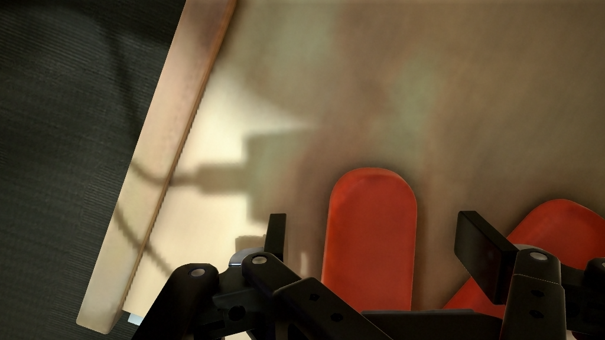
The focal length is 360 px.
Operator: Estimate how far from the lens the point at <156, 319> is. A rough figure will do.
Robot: 0.09 metres.
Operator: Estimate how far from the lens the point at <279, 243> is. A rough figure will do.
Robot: 0.13 metres.
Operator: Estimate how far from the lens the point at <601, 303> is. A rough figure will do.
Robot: 0.11 metres.
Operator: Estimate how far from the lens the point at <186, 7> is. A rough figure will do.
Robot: 0.15 metres.
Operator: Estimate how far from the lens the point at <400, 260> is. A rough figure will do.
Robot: 0.16 metres.
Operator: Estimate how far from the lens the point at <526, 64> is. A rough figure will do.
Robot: 0.16 metres.
